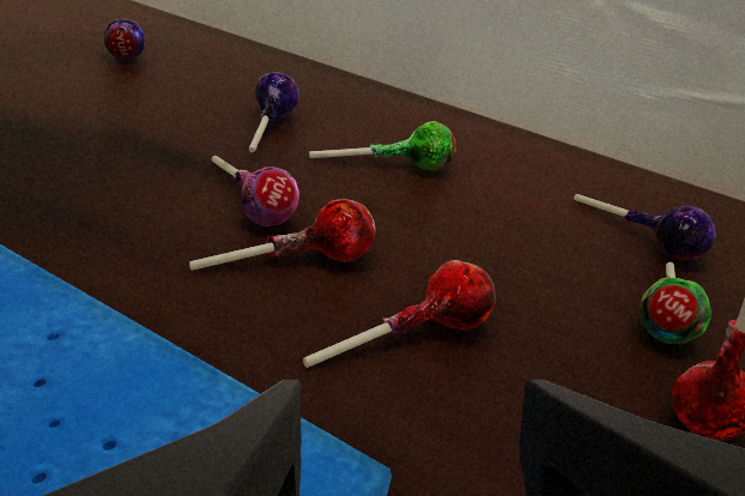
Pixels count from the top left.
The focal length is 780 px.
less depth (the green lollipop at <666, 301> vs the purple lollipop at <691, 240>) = green lollipop
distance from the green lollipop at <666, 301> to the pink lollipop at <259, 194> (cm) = 17
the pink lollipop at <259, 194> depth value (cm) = 33
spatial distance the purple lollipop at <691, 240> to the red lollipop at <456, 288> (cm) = 15
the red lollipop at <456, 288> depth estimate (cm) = 28
